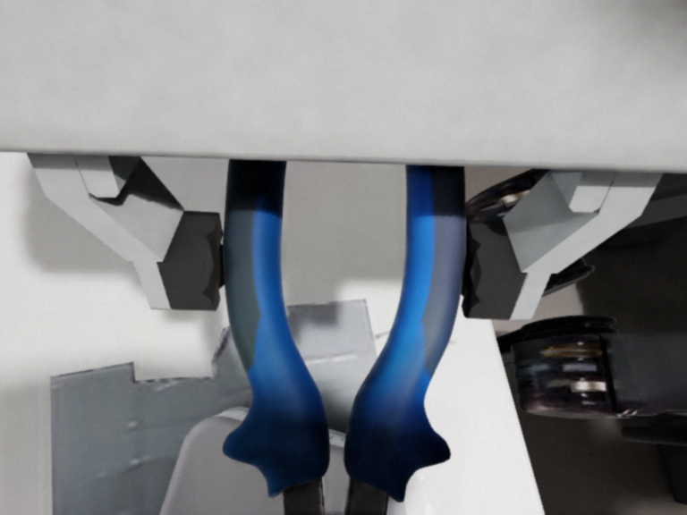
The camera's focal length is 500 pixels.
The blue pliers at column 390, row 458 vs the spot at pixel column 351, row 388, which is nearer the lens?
the blue pliers at column 390, row 458

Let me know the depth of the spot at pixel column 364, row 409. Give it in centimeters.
about 10.5 cm

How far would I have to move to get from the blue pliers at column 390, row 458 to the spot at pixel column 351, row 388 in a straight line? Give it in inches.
about 6.8 in

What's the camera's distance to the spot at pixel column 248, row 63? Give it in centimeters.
about 6.7 cm

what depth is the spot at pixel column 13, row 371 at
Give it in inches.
about 10.6 in

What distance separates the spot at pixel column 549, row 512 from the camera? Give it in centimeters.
about 93.0 cm

